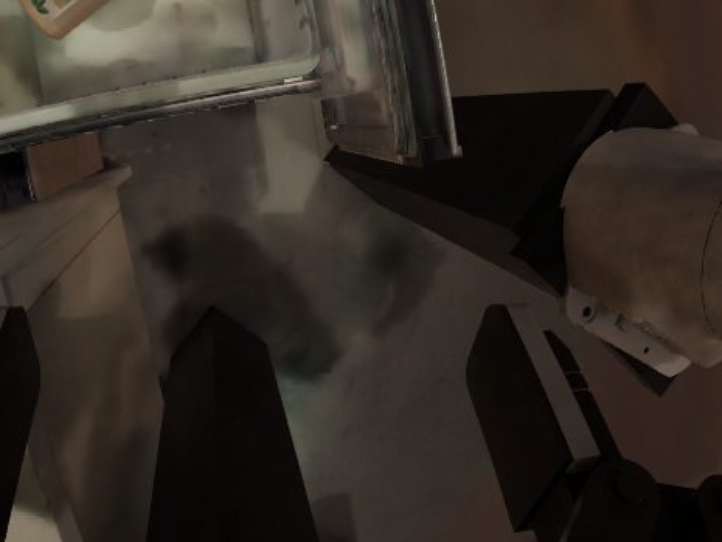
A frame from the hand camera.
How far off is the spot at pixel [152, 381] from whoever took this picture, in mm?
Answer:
1068 mm
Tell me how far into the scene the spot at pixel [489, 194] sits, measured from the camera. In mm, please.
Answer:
540 mm
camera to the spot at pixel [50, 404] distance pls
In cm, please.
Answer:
48.6 cm
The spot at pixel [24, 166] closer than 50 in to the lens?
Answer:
yep
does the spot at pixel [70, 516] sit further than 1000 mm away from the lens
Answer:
nope
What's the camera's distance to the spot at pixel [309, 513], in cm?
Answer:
71.1 cm
